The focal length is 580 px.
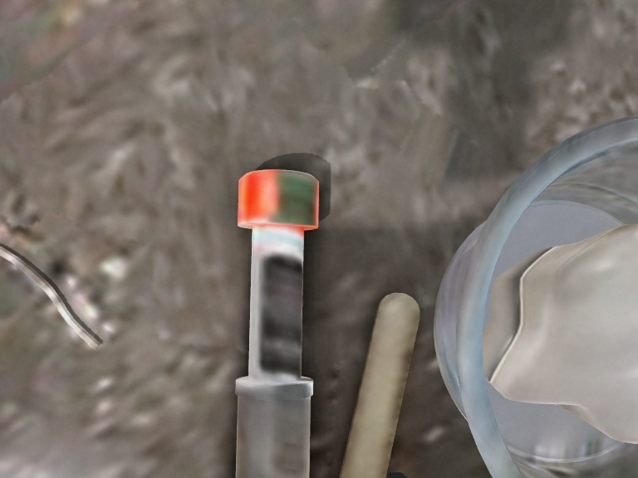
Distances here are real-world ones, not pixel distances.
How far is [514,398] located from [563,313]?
0.79 inches

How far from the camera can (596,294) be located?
0.119m

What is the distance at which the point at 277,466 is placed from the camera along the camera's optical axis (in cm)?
13.2

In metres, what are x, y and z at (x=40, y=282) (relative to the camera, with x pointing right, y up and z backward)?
(-0.069, -0.011, -0.144)

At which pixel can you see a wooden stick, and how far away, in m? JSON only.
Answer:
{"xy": [391, 368], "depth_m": 0.153}

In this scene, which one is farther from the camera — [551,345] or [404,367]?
[404,367]

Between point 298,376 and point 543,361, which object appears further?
point 298,376

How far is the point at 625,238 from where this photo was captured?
0.121 meters

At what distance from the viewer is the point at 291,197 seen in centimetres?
13.6

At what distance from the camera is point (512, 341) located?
5.32 inches

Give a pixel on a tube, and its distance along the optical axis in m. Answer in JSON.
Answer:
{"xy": [282, 218], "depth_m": 0.135}

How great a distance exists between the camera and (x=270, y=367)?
0.136 meters

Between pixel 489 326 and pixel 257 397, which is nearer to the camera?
pixel 257 397

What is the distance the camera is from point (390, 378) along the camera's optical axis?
153 millimetres

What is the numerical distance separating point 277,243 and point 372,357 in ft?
0.134

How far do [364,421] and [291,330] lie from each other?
0.034m

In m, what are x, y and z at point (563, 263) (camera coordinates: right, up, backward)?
(0.051, -0.005, -0.122)

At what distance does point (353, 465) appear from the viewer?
150 mm

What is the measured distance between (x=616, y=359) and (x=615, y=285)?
0.049 ft
